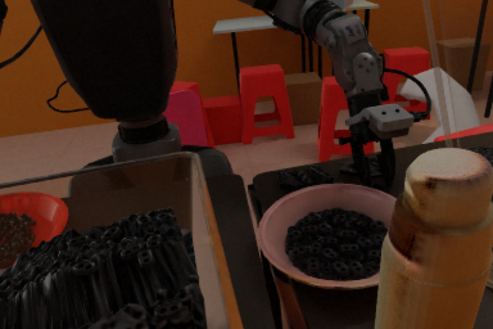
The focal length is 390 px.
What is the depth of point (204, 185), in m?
0.35
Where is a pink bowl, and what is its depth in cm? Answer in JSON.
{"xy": [329, 199], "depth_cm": 54.6}
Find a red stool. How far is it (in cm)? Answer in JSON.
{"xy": [274, 76], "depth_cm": 234.9}
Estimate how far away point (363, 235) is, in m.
0.48
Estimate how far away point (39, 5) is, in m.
0.57
